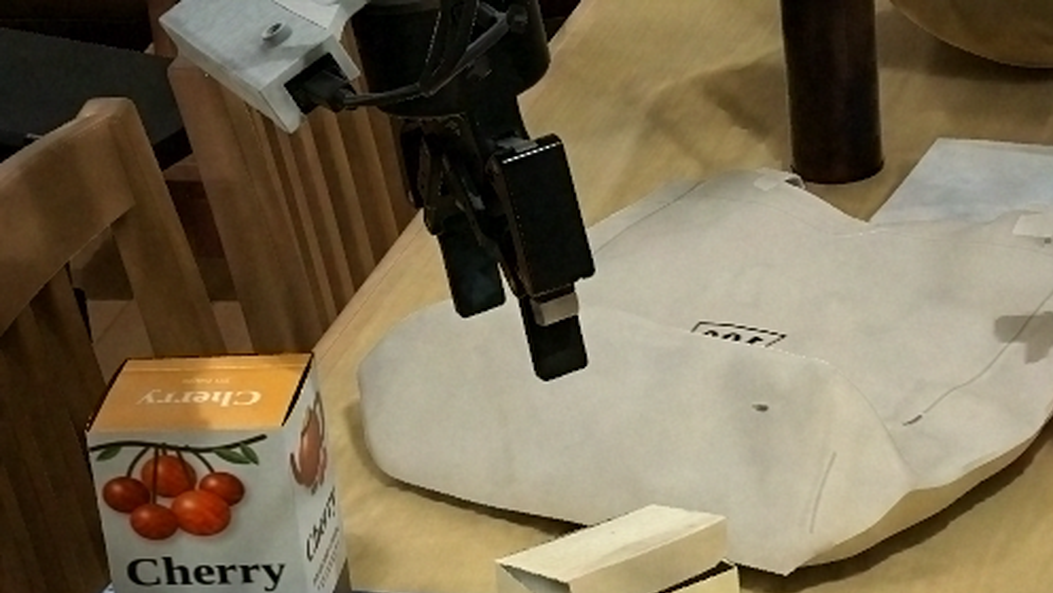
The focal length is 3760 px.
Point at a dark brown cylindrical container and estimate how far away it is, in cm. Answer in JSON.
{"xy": [837, 153], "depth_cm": 218.2}
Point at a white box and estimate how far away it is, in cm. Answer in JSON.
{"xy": [206, 558], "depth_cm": 160.7}
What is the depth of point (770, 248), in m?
1.998
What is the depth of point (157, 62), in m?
2.342
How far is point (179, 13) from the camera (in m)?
1.515
